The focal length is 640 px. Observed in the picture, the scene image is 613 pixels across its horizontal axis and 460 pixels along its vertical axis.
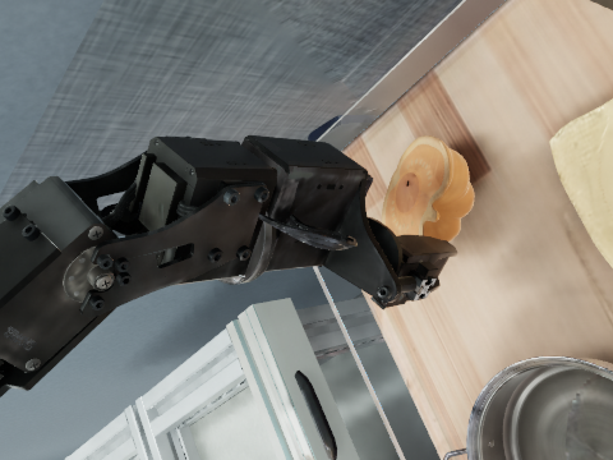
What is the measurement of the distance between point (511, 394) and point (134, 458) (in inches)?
18.67

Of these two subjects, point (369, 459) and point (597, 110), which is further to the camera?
point (369, 459)

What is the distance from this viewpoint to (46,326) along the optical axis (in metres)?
0.188

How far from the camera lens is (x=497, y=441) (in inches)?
12.26

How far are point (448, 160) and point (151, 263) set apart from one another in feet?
0.515

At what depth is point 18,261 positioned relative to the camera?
177mm

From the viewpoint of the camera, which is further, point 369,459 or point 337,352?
point 369,459

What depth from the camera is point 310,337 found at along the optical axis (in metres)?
0.529

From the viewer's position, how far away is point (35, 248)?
17.8 cm

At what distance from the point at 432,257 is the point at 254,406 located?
0.316 metres

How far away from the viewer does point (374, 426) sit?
82.1cm

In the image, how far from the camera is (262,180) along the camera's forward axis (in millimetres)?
217

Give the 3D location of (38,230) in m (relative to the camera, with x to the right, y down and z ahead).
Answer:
(-0.075, 0.000, 0.181)

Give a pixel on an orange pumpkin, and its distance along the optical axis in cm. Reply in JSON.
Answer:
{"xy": [437, 178], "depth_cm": 30.2}

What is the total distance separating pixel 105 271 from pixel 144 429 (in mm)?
452

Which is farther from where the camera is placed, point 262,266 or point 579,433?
point 579,433

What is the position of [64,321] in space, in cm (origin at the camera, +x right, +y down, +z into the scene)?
(-7.2, 2.7, 19.1)

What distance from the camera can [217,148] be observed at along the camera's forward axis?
0.222 m
